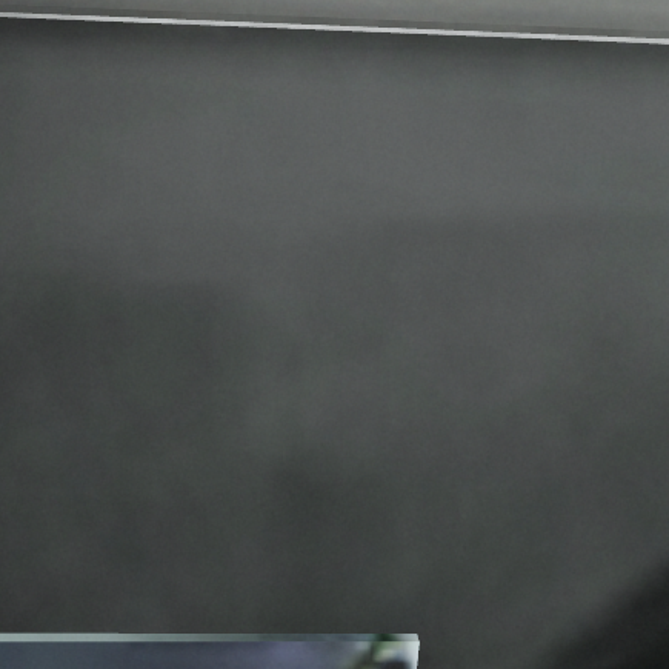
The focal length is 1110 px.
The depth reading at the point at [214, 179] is 15 cm.
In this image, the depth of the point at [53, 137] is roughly 14 cm.
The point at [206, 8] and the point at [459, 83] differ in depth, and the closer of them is the point at [206, 8].
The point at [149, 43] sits 14 cm from the camera.
